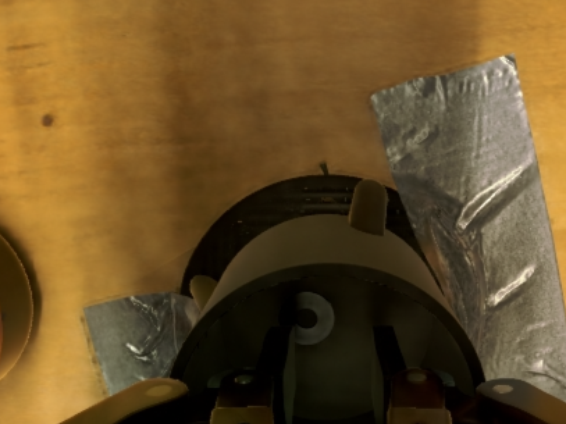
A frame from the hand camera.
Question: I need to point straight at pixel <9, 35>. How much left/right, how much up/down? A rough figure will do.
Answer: Aligning the claw with pixel <9, 35> in the gripper's frame takes 4 inches to the left and 4 inches up.

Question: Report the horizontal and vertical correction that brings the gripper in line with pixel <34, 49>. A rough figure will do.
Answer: Before approaching pixel <34, 49>, the arm must first move 4 inches to the left and 4 inches up.

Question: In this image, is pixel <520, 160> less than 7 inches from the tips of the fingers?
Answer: yes

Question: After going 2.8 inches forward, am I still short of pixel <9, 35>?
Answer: no

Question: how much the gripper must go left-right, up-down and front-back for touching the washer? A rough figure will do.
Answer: Reaching the washer means the fingers travel 0 inches to the left, 0 inches up and 1 inch forward.

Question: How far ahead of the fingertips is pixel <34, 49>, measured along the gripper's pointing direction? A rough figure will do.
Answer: Counting only the direction the gripper points, pixel <34, 49> is ahead of the jaw tips by 1 inch.

